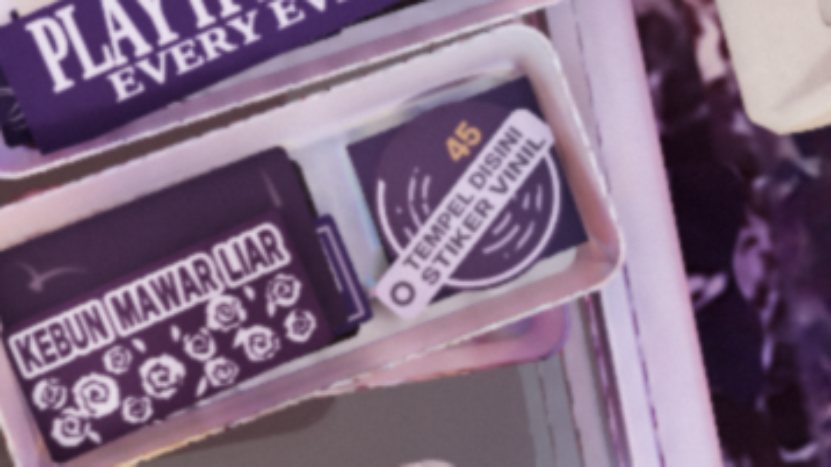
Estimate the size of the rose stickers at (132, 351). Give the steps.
Physical span ≈ 9.3 cm
Opposite edges: (26, 399), (306, 275)
Span in pixels = √((306 − 26)² + (399 − 275)²) = 306 px
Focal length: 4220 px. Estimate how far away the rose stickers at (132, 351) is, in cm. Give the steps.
Depth = focal length × physical span / span in pixels = 4220 × 9.3 / 306 = 128.3 cm
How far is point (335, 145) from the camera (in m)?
1.334
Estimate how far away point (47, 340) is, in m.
1.298
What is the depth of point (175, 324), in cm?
130.3
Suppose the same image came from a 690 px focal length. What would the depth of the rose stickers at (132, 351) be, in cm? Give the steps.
Depth = focal length × physical span / span in pixels = 690 × 9.3 / 306 = 21.0 cm
